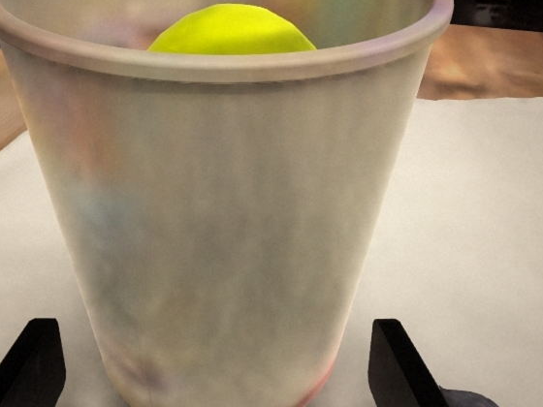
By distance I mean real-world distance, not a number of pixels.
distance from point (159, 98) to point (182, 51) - 1.7 inches
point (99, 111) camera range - 3.3 inches
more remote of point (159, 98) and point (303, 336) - point (303, 336)
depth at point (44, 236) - 8.5 inches
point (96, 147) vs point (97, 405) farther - point (97, 405)
